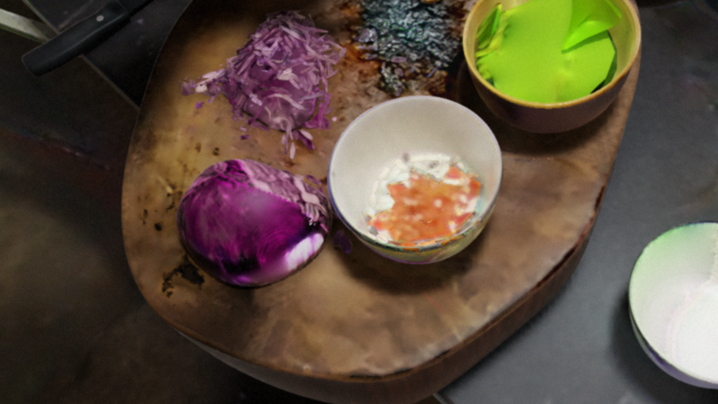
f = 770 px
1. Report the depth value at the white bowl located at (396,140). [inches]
About 20.9 inches.
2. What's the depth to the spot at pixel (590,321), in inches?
The depth is 21.8 inches.
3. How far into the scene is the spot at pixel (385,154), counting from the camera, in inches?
It's about 21.0 inches away.
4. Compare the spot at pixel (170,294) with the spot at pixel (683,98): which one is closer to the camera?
The closer one is the spot at pixel (170,294).
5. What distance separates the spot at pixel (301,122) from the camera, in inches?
Close to 22.6 inches.
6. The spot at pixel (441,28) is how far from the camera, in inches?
Close to 23.5 inches.
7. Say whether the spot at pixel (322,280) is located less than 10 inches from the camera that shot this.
No
